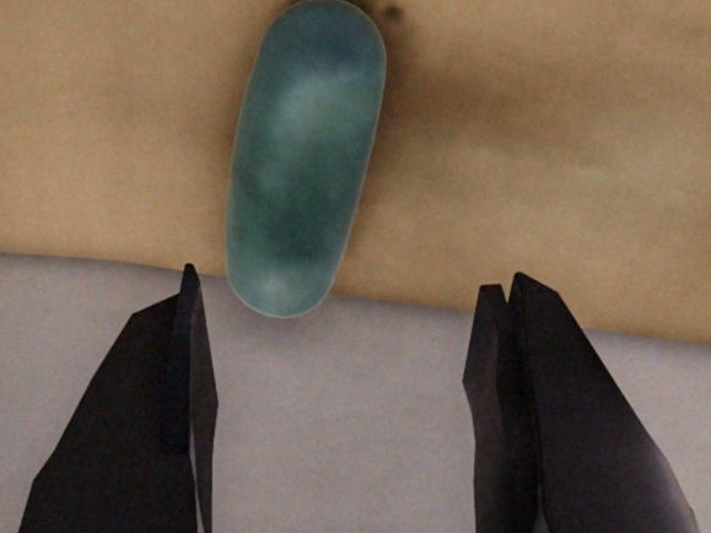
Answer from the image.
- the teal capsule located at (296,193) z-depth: 138 mm.
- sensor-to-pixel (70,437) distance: 89 mm.
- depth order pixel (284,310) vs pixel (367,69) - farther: Pixel (284,310).
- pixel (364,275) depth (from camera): 189 mm.
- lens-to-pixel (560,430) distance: 91 mm.
